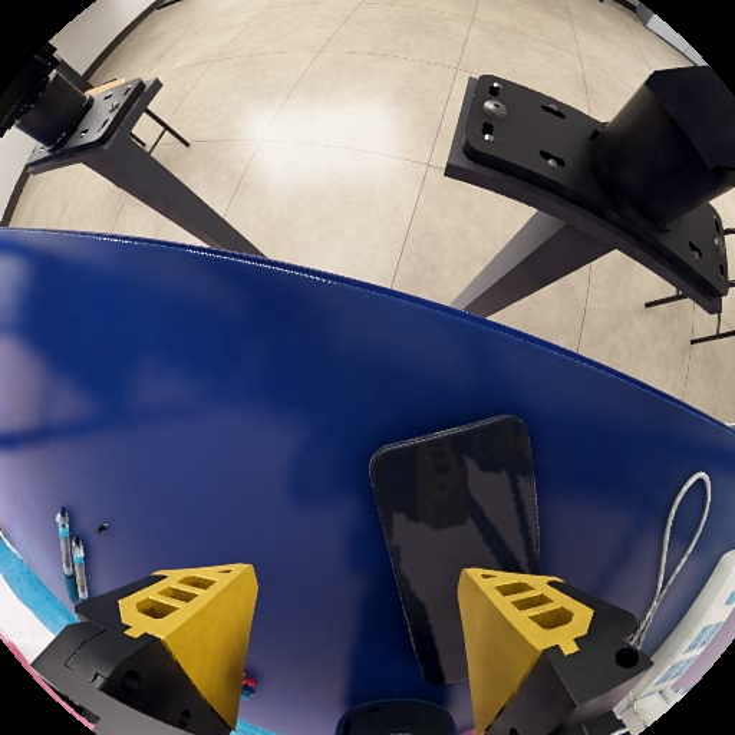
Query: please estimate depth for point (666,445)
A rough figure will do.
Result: around 12 centimetres
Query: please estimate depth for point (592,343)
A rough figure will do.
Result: around 81 centimetres
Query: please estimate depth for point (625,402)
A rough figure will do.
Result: around 13 centimetres
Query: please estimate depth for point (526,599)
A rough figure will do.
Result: around 6 centimetres
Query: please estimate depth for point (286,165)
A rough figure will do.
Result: around 87 centimetres
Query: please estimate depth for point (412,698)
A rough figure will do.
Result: around 13 centimetres
